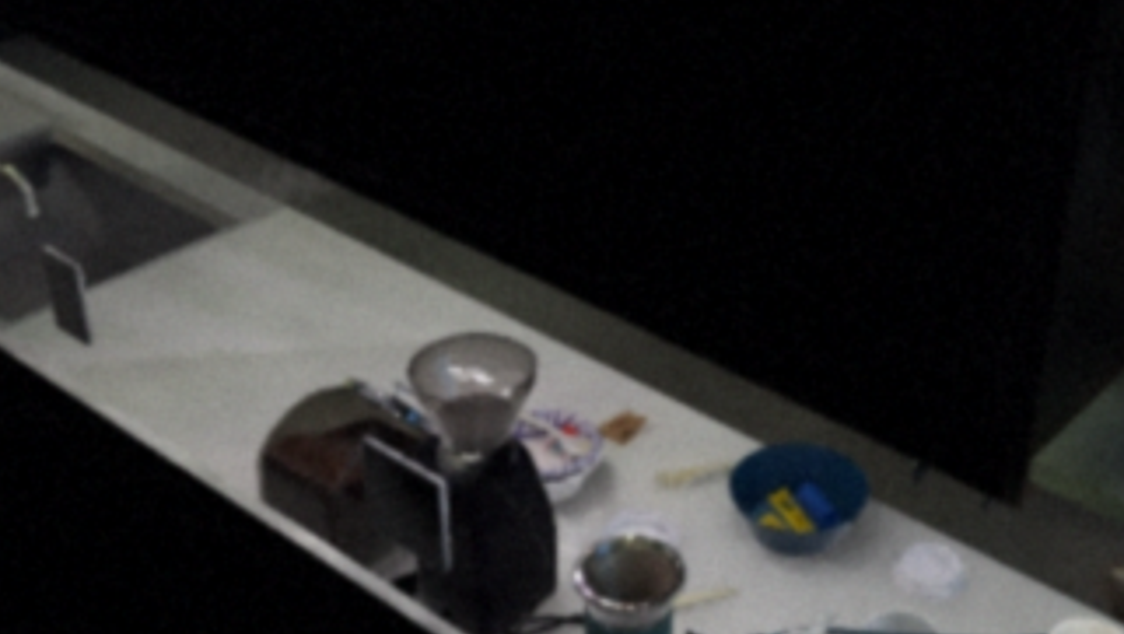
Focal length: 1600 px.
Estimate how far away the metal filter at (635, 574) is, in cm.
160.0
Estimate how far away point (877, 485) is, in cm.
349.4
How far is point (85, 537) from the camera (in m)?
2.21
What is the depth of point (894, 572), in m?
1.97
